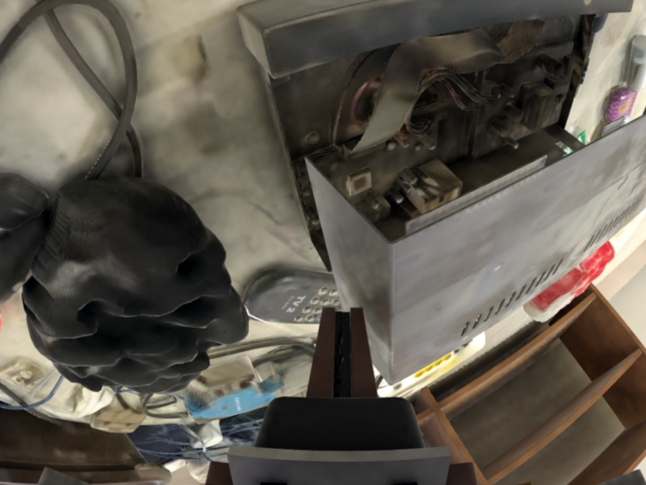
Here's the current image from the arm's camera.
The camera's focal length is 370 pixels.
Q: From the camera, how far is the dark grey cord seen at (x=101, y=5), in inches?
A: It's about 3.8 inches away.
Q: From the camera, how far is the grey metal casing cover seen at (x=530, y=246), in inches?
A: It's about 4.8 inches away.
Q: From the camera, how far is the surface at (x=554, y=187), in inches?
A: It's about 3.8 inches away.
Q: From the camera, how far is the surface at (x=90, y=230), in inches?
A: It's about 4.5 inches away.
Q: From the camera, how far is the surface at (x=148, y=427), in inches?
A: It's about 17.2 inches away.
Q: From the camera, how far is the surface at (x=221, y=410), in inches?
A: It's about 12.4 inches away.
